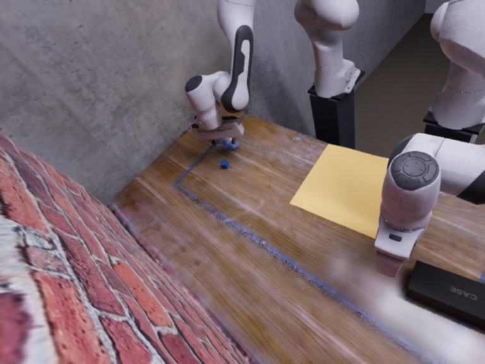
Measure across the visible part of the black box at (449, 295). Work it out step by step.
Actual span ≈ 9.3 cm
Opposite edges: (444, 311), (457, 274)
Apparent span = √((457 − 444)² + (311 − 274)²) = 39 px
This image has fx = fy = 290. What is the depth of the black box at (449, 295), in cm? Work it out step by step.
Distance from the camera = focal length × actual span ÷ apparent span = 290 × 9.3 ÷ 39 = 69.2 cm
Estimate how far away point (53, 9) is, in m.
0.933
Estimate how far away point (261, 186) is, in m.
1.100
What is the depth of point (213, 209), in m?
1.104
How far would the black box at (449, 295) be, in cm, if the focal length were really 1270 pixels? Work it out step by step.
Distance from the camera = focal length × actual span ÷ apparent span = 1270 × 9.3 ÷ 39 = 302.8 cm
